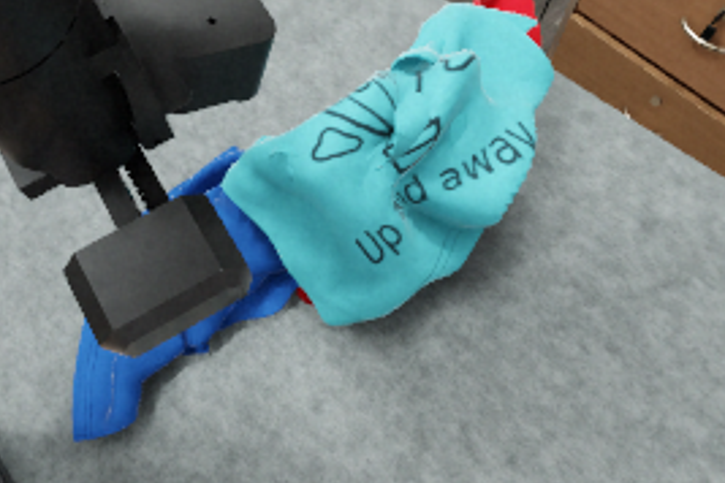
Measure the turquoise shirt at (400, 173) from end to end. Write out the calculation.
Actual size: about 24.3 cm
Endpoints: (282, 258), (550, 66)
Size in pixels = sqrt((550 - 282)^2 + (258 - 66)^2) = 330 px
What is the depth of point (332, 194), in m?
0.333
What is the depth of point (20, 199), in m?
0.477
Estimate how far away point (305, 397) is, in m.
0.382
